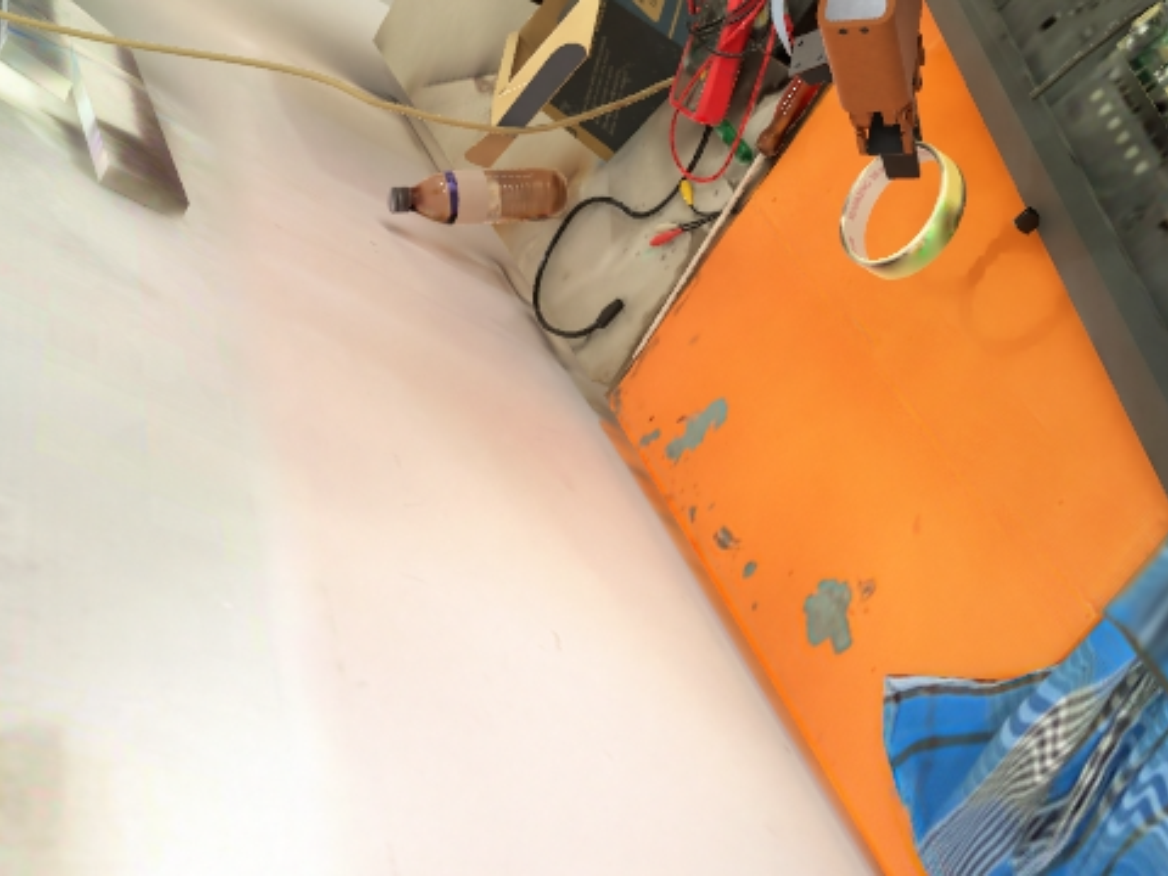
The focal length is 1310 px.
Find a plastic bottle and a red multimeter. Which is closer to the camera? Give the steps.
Plastic bottle: at (497, 188), depth ~ 143.4 cm
Red multimeter: at (704, 47), depth ~ 120.7 cm
Comparison: 120.7 < 143.4
Answer: red multimeter
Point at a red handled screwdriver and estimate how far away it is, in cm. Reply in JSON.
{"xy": [772, 139], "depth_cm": 116.3}
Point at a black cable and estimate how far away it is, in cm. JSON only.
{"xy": [602, 322], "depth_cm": 131.7}
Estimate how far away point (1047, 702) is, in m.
0.743
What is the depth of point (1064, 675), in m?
0.741
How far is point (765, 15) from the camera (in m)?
1.195
